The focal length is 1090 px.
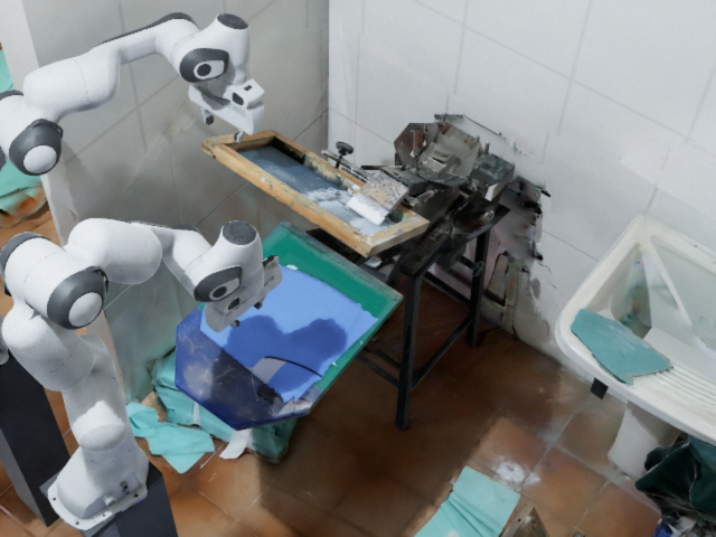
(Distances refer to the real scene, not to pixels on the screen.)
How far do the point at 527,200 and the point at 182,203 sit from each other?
99.8cm

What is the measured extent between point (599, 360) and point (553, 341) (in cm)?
94.3

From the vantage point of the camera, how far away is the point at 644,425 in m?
3.178

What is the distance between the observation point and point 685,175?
2.753 meters

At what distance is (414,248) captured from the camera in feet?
9.778

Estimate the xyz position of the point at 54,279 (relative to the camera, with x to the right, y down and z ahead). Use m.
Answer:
(-0.511, 0.018, 1.836)

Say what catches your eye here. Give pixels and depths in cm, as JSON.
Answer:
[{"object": "teal cloth", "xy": [615, 351], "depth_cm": 268.4}]

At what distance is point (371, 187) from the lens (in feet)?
8.490

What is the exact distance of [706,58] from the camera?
2.487 m

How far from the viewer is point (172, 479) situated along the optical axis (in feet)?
10.950

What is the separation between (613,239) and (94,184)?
1427mm

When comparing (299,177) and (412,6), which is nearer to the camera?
(299,177)

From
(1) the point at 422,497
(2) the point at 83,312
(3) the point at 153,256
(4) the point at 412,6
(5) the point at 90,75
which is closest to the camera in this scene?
(2) the point at 83,312

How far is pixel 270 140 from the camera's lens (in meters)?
2.727

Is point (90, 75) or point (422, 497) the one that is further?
point (422, 497)

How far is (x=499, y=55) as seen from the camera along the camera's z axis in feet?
9.483

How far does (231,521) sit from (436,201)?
1.138 meters

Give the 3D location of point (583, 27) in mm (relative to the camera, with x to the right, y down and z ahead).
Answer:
(547, -585, 2652)
